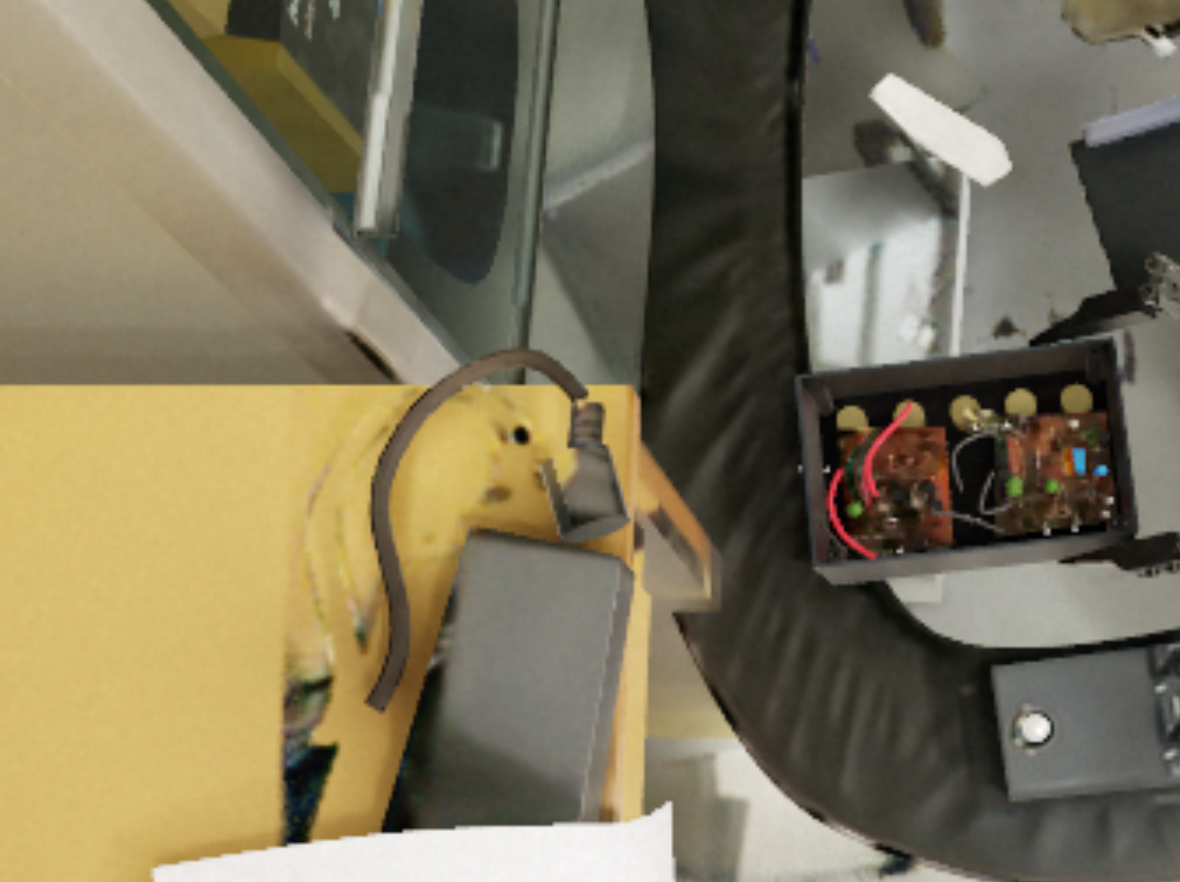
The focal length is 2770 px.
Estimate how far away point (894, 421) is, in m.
1.279
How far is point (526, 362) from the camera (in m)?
1.011
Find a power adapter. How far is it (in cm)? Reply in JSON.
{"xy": [491, 715], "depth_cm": 97.4}
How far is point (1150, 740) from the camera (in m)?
1.226
